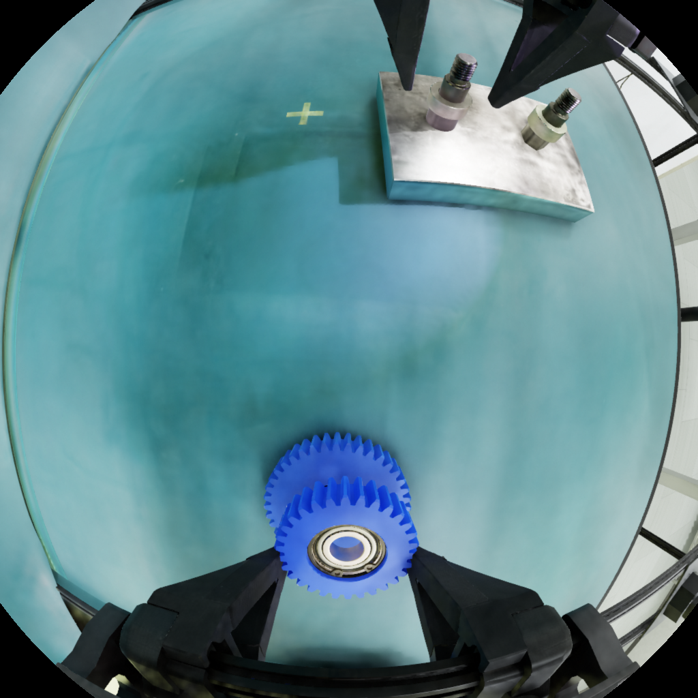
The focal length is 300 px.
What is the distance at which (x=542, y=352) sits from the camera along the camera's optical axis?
16.9 centimetres

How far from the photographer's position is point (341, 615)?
0.170 m

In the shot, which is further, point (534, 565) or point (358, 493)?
point (534, 565)

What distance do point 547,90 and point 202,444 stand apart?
0.432 metres

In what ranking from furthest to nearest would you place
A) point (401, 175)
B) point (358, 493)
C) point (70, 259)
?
point (70, 259), point (401, 175), point (358, 493)

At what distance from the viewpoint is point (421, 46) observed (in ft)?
0.543

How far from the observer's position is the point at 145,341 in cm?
16.7

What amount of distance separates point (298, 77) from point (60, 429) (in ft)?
1.178

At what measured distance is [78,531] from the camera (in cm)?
16.8

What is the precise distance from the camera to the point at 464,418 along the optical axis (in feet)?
0.555

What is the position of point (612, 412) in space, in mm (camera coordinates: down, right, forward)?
(51, 214, 171)

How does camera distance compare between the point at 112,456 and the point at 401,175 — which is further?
the point at 112,456

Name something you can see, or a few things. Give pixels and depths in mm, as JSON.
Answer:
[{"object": "spacer collar", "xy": [461, 108], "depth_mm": 116}, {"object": "small gear", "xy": [323, 568], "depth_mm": 111}]

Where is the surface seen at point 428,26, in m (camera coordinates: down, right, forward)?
(-0.327, 0.081, 0.165)

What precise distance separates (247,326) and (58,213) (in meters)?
0.245

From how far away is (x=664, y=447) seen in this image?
173 millimetres

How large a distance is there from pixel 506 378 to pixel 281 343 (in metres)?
0.139

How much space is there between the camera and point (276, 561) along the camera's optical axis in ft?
0.335
